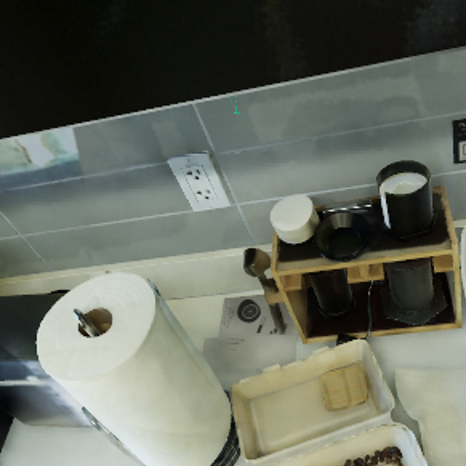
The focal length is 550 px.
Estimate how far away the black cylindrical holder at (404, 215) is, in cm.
71.7
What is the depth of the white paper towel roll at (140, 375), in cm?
63.4
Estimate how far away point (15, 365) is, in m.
0.78
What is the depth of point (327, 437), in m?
0.76
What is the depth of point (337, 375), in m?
0.85
